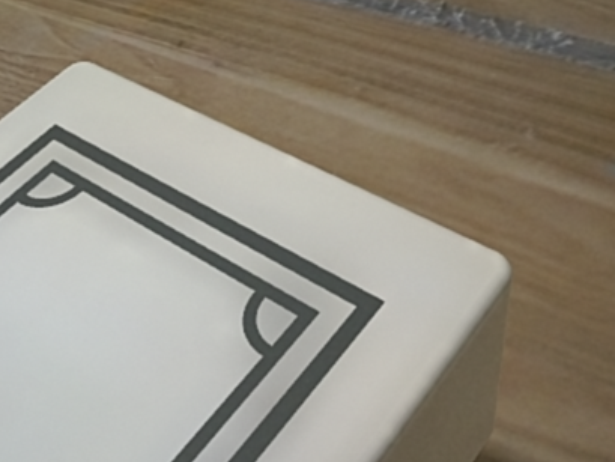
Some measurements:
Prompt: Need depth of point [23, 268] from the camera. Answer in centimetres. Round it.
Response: The depth is 16 cm.

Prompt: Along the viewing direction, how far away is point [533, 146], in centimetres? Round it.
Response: 39 cm, roughly.

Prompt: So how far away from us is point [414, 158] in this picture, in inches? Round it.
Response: 15 in.

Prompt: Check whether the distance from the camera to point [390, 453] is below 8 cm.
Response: nope

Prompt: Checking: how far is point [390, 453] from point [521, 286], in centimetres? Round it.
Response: I'd say 22 cm.

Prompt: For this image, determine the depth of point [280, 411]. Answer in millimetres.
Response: The depth is 136 mm.

